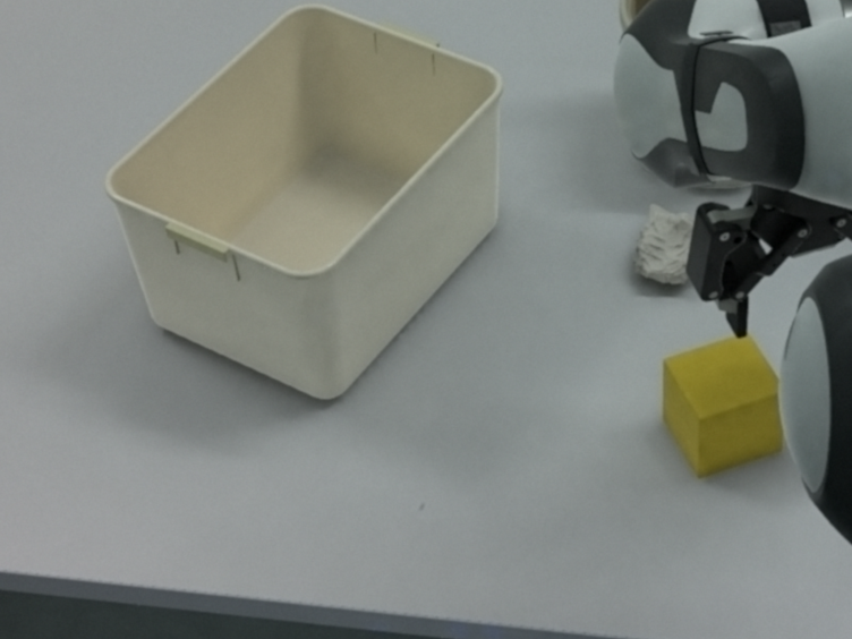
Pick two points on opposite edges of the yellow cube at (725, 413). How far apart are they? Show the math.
Real size ≈ 8.3 cm
Edges: (703, 345), (742, 464)
Size in the image = √((742 − 703)² + (464 − 345)²) = 125 px
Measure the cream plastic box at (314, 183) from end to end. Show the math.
Real size ≈ 27.4 cm
Edges: (178, 334), (439, 46)
Size in the image = √((439 − 178)² + (334 − 46)²) = 389 px
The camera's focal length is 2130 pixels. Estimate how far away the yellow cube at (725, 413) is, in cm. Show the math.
Depth = focal length × real size ÷ size in the image = 2130 × 8.3 ÷ 125 = 141.4 cm
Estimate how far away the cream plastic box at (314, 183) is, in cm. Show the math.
Depth = focal length × real size ÷ size in the image = 2130 × 27.4 ÷ 389 = 150.0 cm
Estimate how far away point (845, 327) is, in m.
0.70
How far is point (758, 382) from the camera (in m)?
1.39
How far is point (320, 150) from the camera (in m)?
1.64
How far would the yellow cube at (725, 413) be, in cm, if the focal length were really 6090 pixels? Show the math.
Depth = focal length × real size ÷ size in the image = 6090 × 8.3 ÷ 125 = 404.4 cm
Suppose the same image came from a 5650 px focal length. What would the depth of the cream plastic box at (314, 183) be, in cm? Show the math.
Depth = focal length × real size ÷ size in the image = 5650 × 27.4 ÷ 389 = 398.0 cm
